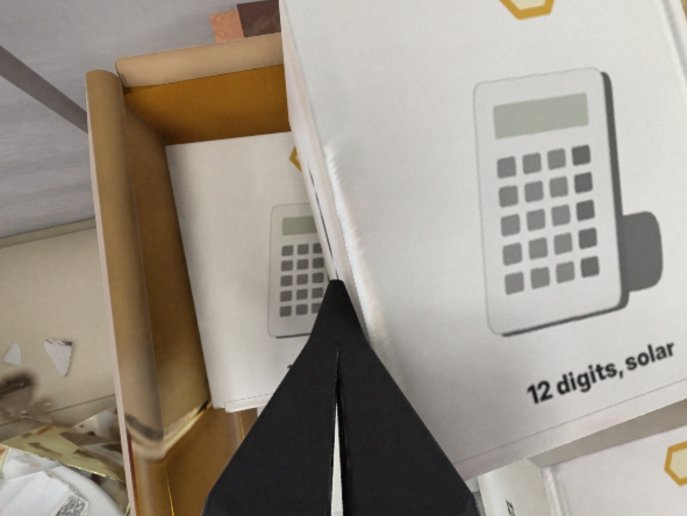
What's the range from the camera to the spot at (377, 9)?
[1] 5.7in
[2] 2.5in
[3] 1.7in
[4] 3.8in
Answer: [4]
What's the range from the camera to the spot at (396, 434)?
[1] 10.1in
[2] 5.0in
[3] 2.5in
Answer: [3]
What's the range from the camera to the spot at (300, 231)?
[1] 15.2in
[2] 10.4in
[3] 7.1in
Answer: [3]
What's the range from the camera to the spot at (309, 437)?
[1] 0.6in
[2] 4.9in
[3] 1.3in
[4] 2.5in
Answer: [4]
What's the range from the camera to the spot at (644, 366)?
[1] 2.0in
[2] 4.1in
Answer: [2]
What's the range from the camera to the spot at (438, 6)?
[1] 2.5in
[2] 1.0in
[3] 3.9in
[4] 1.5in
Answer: [3]
